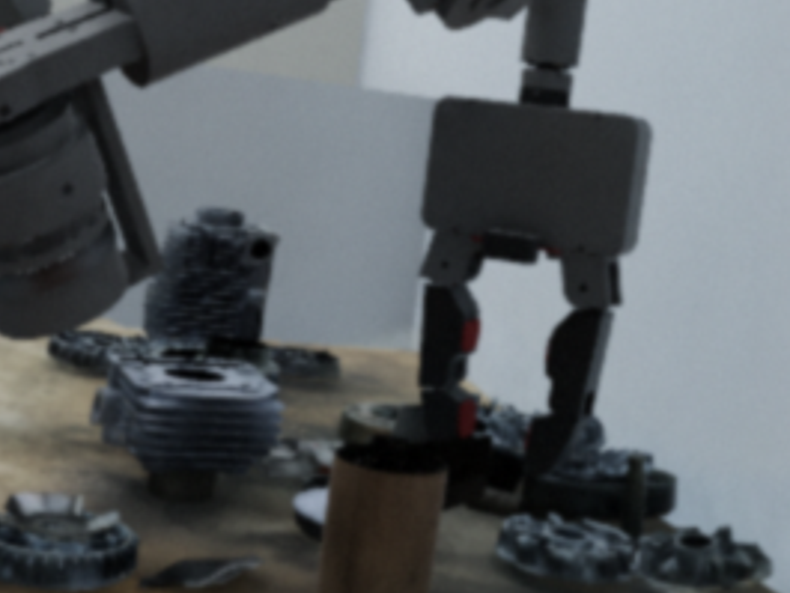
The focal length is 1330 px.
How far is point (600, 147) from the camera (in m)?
1.05
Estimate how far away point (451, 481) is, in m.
0.93
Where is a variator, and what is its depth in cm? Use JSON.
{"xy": [529, 552], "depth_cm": 97.8}
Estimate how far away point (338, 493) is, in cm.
87.0
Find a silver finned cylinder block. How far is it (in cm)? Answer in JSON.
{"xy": [180, 439], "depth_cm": 102.4}
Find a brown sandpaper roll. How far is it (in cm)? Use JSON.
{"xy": [374, 525], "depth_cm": 85.6}
